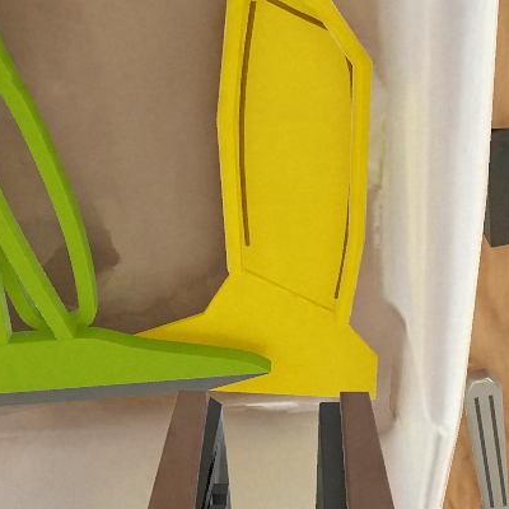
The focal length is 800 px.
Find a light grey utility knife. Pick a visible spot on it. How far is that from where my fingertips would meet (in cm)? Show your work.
Where the fingertips would meet: at (274, 455), depth ≈ 12.3 cm
Light grey utility knife: at (485, 446), depth ≈ 35.2 cm
Forward = object depth − fingertip depth = 35.2 − 12.3 = 22.9 cm
Right of the fingertips ≈ 8.9 cm
Down from the fingertips ≈ 5.3 cm
Total distance = √(forward² + right² + down²) = √(22.9² + 8.9² + 5.3²) = 25.1 cm
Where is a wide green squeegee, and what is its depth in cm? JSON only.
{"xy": [0, 365], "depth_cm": 30.7}
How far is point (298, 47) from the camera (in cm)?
24.2
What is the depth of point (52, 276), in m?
0.298
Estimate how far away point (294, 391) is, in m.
0.333
